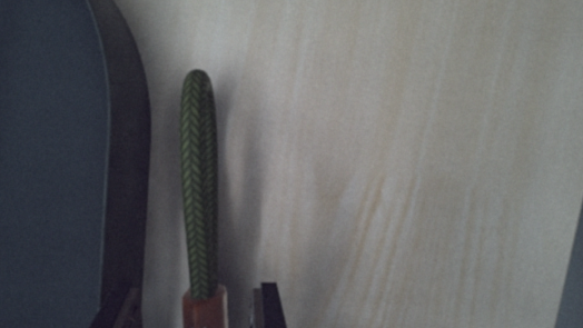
Input: In three-dimensional space, how far apart are pixel (447, 242) and pixel (91, 281)? Tell me briefly.
Output: Around 12 cm.
Input: Estimate the distance from the camera to the keychain at (201, 159). Tell me briefly.
Output: Around 11 cm.
Input: how far pixel (20, 320) from the keychain at (201, 159)
Tell me briefly.
Output: Best guess: 10 cm.
Input: I want to know how far pixel (522, 282) is from the camera. Tell me briefly.
Output: 13 cm or so.
Input: How far away from the viewer does pixel (316, 133) sit? Answer in a sentence.
Output: It's 13 cm away.
Input: What's the distance to pixel (20, 320) from the camera position? Tell me briefly.
Output: 14 cm from the camera.
Input: Checking: how far is pixel (522, 282) from pixel (292, 224)? Tell me briefly.
Output: Around 7 cm, point to point.
